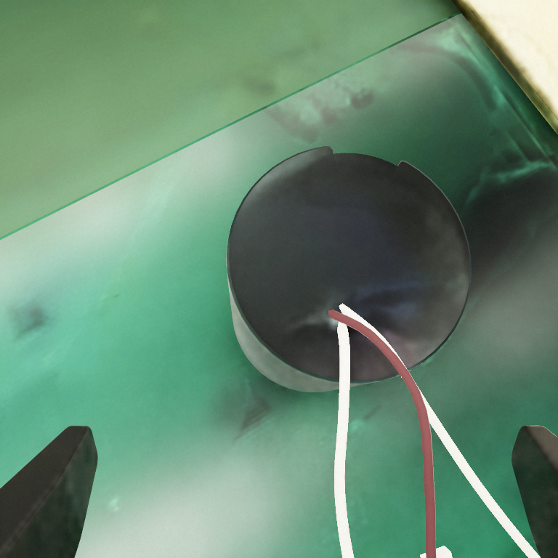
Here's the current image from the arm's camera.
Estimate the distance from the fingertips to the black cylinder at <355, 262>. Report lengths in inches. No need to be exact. approximately 3 in
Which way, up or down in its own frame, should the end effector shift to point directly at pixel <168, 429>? down
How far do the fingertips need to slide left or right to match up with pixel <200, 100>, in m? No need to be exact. left 0.05 m
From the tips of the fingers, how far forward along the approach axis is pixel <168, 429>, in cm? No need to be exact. approximately 10 cm
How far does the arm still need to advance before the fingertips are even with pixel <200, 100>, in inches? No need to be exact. approximately 9 in
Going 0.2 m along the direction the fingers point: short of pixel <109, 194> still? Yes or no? no
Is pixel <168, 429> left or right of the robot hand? left
